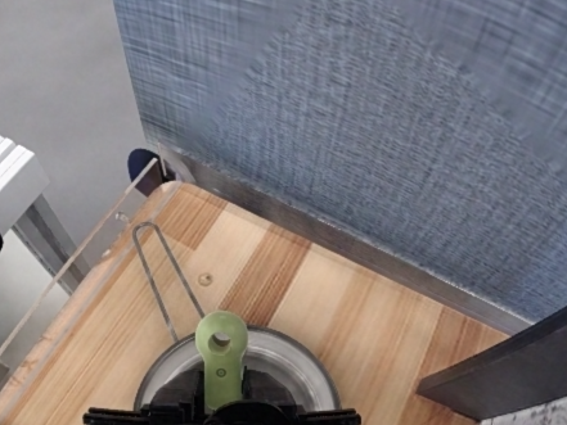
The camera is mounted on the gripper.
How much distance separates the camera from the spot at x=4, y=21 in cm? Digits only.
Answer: 127.9
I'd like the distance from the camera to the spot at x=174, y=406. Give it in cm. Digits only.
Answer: 13.0
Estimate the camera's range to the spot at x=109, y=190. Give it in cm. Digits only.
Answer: 90.4
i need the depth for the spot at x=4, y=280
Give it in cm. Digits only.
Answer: 56.8
